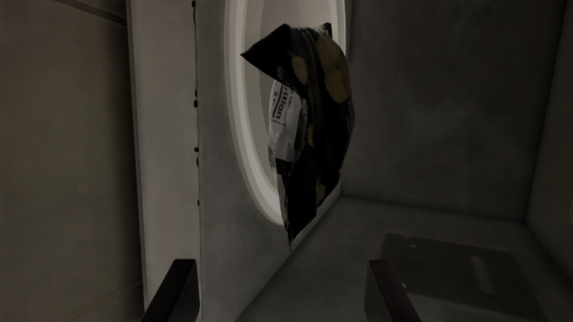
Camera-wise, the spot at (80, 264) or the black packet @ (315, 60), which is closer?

the spot at (80, 264)

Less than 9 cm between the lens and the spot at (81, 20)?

no

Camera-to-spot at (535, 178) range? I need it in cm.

about 40.6 cm

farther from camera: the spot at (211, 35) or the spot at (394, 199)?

the spot at (394, 199)

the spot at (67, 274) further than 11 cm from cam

yes

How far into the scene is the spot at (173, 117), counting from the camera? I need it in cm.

about 16.9 cm

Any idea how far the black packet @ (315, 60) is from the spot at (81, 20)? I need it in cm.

about 12.4 cm

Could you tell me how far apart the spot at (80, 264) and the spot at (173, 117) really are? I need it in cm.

about 9.1 cm

